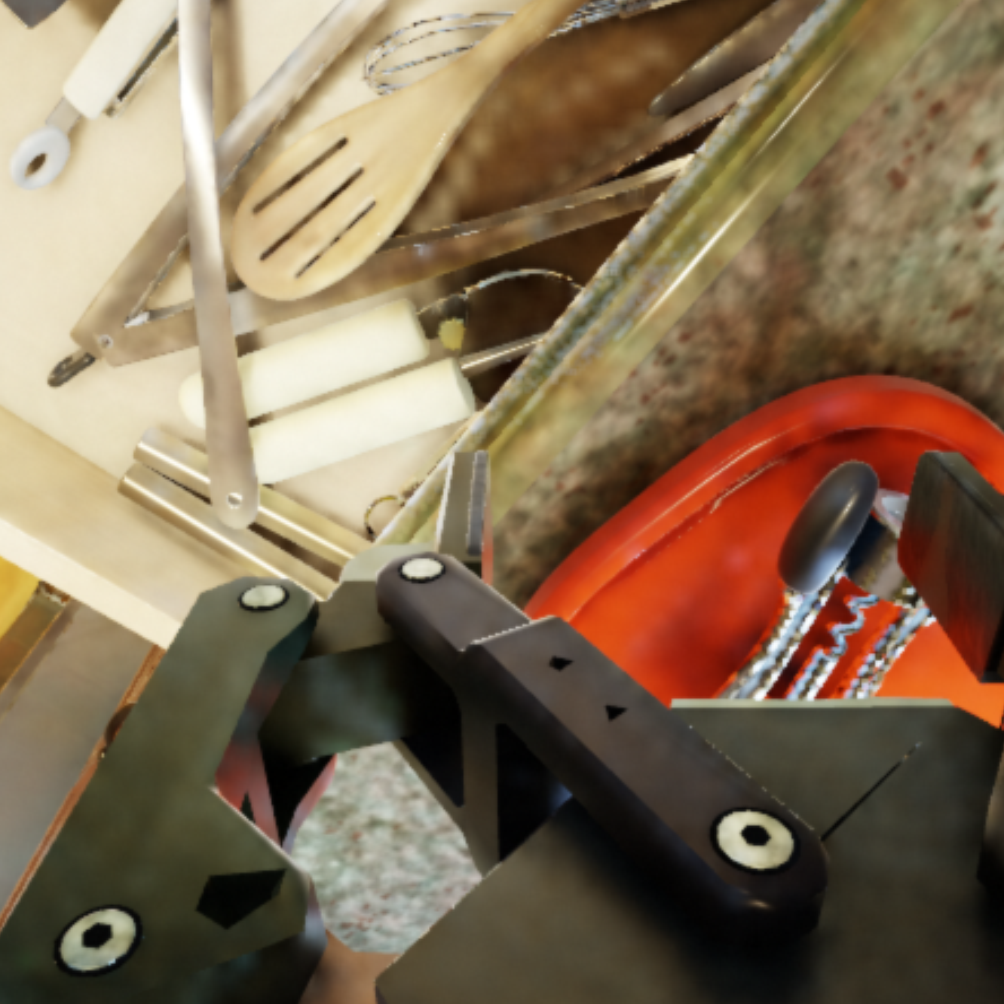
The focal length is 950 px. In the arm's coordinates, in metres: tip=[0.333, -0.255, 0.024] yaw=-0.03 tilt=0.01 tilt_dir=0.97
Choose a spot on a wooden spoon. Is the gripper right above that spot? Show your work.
Wooden spoon: pixel (383, 136)
Where the gripper would land: (642, 347)
Error right in the image ≈ -0.077 m
Error up in the image ≈ 0.034 m
Image right, in the arm's axes = (cos(yaw), sin(yaw)) = (cos(-0.03), sin(-0.03)) = (1.000, -0.030)
Image up, in the arm's axes = (-sin(yaw), cos(yaw)) = (0.030, 1.000)
Move = error right × image right + error up × image up = -0.077 × (1.000, -0.030) + 0.034 × (0.030, 1.000) = (-0.076, 0.036) m
New position = tip + move = (0.333, -0.255) + (-0.076, 0.036) = (0.257, -0.219) m
Distance to move = √((-0.076)² + 0.036²) = 0.084 m
Lined up (within 0.02 m)? 0.084 ≥ 0.02, so no
